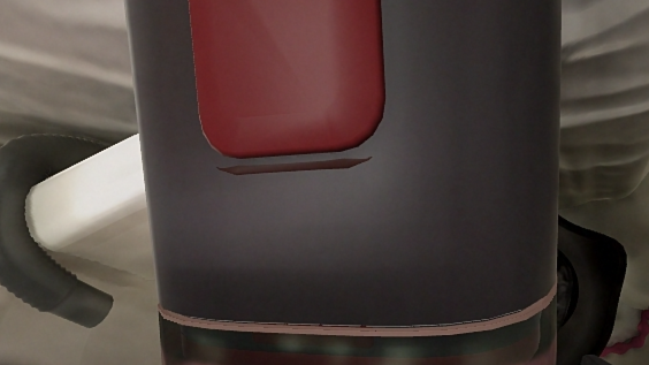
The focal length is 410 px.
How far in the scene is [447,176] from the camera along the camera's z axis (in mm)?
60

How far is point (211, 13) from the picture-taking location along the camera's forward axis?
0.073 m

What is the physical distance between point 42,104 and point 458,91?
35.5 cm

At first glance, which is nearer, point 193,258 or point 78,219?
point 193,258

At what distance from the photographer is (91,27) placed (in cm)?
27.2

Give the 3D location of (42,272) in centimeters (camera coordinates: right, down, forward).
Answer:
(-19.4, 6.7, 33.7)

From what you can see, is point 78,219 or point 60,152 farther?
point 60,152

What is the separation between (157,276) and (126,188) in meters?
0.211

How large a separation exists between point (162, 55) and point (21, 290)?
0.325 meters

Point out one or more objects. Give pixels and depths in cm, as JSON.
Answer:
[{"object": "grey drain hose", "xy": [83, 305], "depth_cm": 35.1}]

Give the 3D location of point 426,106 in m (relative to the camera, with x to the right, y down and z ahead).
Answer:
(0.016, -0.011, 0.061)

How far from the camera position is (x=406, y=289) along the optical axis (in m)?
0.061

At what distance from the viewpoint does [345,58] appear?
0.063 meters

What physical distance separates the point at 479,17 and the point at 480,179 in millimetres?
24

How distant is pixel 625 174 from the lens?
58.5 cm

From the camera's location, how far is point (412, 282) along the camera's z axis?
0.061 meters

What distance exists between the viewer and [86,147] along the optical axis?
0.393 metres

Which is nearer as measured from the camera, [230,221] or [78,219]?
[230,221]
